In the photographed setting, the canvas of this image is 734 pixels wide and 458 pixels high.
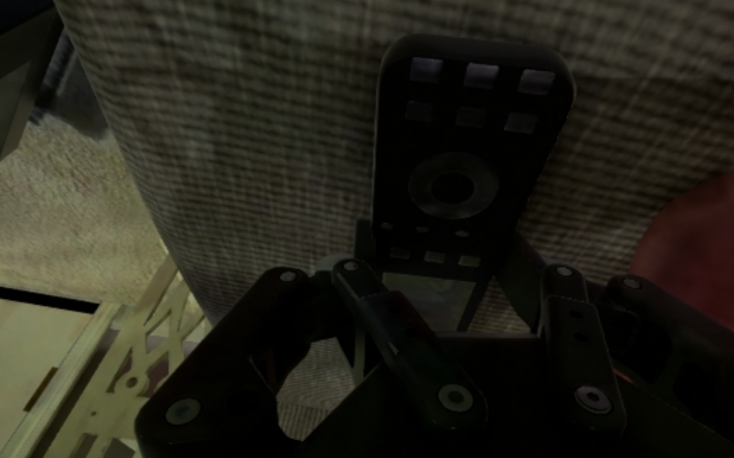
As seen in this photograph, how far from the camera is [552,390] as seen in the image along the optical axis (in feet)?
0.259

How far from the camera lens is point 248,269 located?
230 millimetres

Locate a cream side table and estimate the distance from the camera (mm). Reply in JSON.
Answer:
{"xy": [95, 409], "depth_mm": 596}

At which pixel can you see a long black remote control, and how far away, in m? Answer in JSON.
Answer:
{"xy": [475, 151], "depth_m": 0.119}

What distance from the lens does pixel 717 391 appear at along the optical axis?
86mm

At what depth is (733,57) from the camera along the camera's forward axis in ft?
0.357

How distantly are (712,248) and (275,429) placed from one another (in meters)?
0.161

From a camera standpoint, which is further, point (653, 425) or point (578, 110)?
point (578, 110)

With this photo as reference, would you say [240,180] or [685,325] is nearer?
[685,325]

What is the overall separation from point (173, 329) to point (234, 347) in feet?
2.218

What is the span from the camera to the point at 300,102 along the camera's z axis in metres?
0.143

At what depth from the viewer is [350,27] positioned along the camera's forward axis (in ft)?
0.396

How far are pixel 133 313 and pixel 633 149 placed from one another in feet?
2.499

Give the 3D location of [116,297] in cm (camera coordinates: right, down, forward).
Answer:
(-71.6, 19.6, 119.2)

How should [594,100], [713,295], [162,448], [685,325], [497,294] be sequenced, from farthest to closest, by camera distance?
[497,294], [713,295], [594,100], [685,325], [162,448]

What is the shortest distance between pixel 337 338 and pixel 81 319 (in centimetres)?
134.9

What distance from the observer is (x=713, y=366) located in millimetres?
92

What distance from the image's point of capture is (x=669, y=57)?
112 mm

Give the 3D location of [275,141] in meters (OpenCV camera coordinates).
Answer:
(-0.035, -0.034, 0.158)
